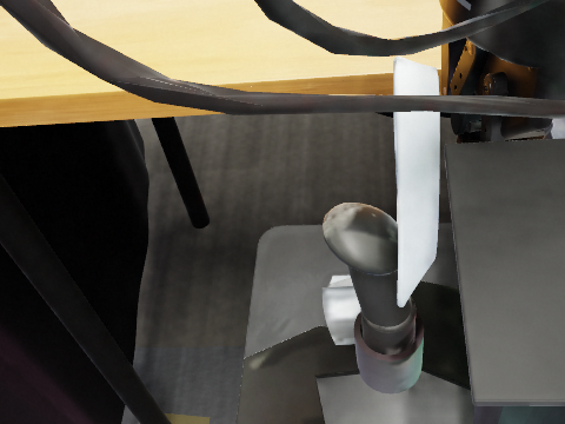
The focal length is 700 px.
Query: Need the camera-distance difference: point column 0, row 119 minus the dark upright handle at column 366, row 246. No need to be exact. Tell me briefly.
Result: Just about 9 in.
Query: Is point column 394, row 186 further back in the scene than point column 399, row 416? (yes/no)
Result: Yes
Query: depth from camera for point column 4, row 55
No need to be exact. Tell me briefly.
Result: 20 in, roughly.
Query: How far from the camera would you say point column 384, row 300 is? No need to be exact. Tell me briefly.
Result: Somewhere near 12 in.
Query: Can you tell how much farther the camera is from point column 115, row 311 than from point column 519, row 148? No need to be exact. Tell me briefly.
Result: Around 40 in, I think.
